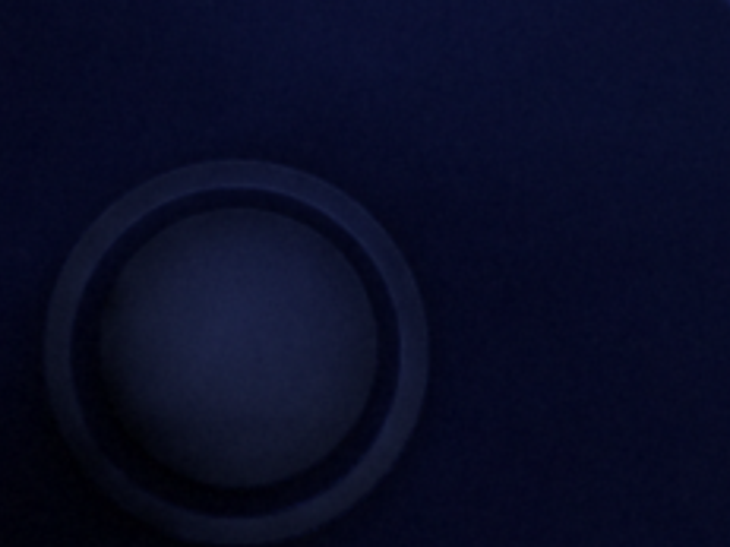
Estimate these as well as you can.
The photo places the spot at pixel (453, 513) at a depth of 3.2 in.
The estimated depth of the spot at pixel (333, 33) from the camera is 2.6 in.
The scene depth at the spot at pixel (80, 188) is 3.3 in.
